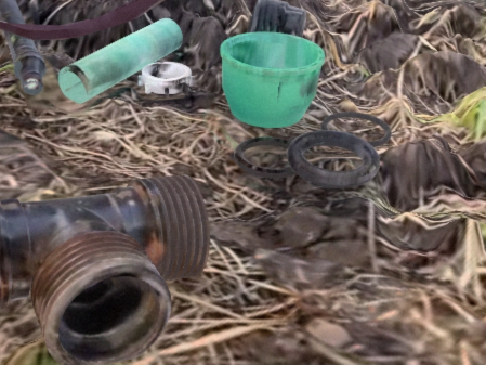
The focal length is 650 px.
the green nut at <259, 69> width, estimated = 6.3 cm
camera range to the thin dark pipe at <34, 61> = 42.9 cm
